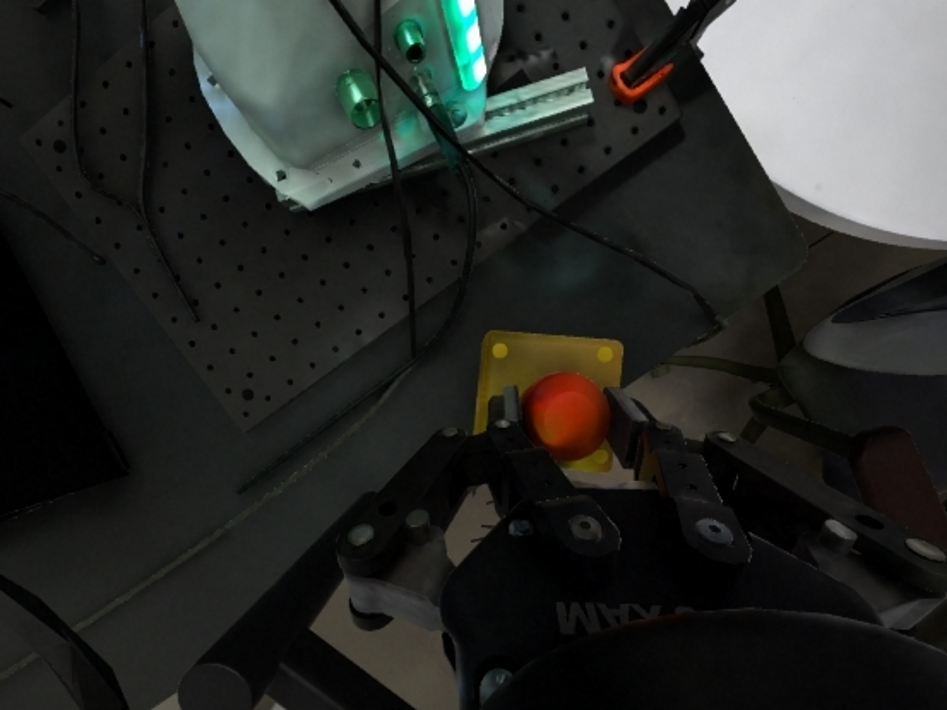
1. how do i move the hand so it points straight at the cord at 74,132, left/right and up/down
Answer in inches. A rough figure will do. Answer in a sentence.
It needs 15 in left and 6 in up.
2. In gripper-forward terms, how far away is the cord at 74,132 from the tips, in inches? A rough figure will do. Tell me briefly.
Around 7 in to go.
